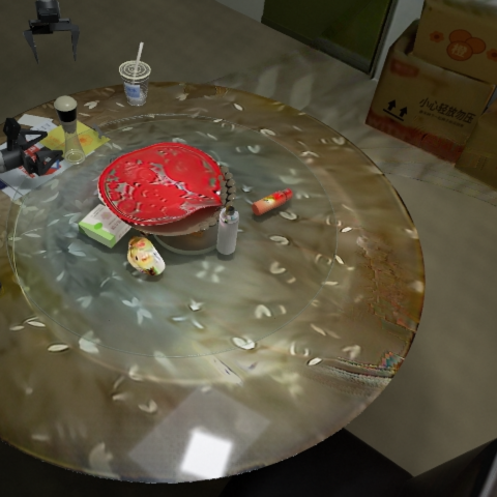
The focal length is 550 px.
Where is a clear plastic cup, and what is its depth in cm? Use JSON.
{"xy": [137, 98], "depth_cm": 178.8}
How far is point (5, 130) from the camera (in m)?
1.391
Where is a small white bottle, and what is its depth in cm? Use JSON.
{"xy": [228, 236], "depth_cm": 136.0}
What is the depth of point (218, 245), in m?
1.402
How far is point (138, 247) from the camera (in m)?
1.369
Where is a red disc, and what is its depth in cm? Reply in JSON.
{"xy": [167, 193], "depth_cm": 140.7}
